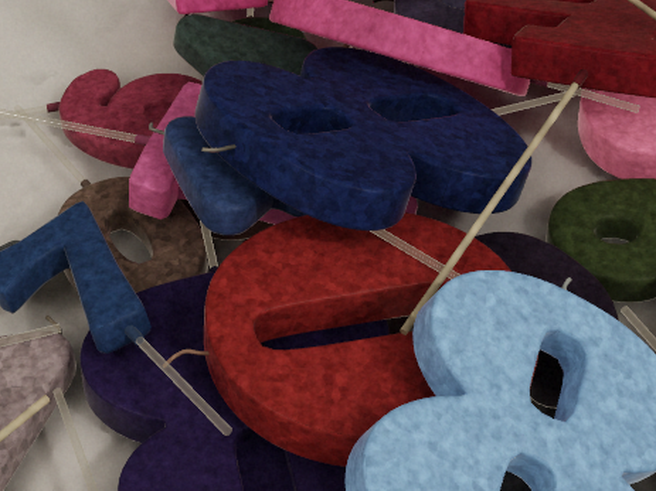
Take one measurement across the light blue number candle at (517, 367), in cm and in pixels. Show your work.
Actual size ~ 4.1 cm
Opposite edges: (517, 273), (517, 476)
Apparent size = 476 - 273 = 203 px
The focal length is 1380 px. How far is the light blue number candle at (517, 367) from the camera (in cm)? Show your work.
Depth = focal length * actual size / apparent size = 1380 * 4.1 / 203 = 27.9 cm
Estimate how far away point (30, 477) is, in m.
0.301
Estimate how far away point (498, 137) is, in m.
0.340
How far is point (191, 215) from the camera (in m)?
0.349
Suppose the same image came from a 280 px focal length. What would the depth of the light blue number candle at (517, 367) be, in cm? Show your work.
Depth = focal length * actual size / apparent size = 280 * 4.1 / 203 = 5.7 cm
